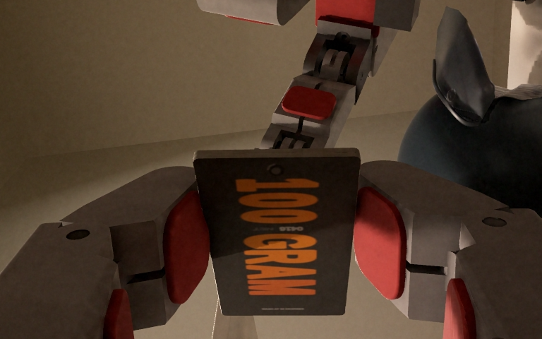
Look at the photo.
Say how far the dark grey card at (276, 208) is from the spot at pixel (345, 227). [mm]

Around 25 millimetres, point to point.

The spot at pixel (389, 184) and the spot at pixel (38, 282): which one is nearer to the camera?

Going with the spot at pixel (38, 282).

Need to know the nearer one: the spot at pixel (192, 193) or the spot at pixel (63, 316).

The spot at pixel (63, 316).

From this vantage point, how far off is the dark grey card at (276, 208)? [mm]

Around 186 millimetres.

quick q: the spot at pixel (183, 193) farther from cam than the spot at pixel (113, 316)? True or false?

True

